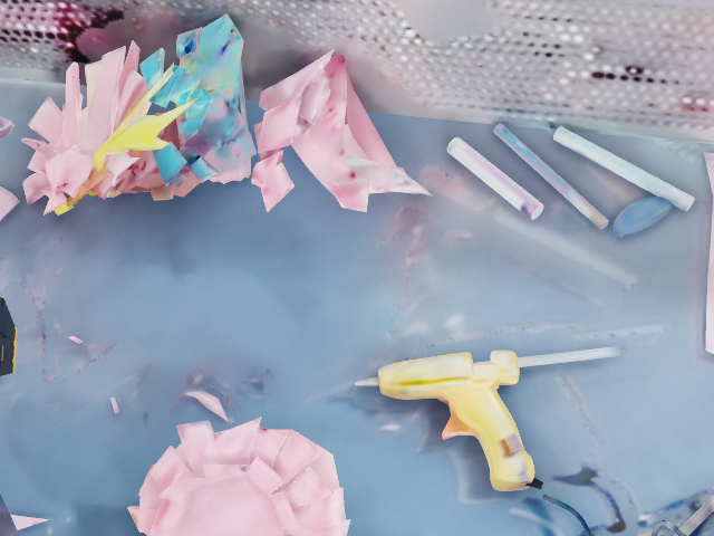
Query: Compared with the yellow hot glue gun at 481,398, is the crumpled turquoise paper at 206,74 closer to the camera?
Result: no
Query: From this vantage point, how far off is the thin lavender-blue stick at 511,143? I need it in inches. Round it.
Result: 36 inches
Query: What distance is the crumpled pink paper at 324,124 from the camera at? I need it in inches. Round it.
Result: 34 inches
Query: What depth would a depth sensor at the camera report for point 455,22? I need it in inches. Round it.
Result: 33 inches
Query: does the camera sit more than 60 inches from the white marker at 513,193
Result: no
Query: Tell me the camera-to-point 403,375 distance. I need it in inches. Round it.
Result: 30 inches
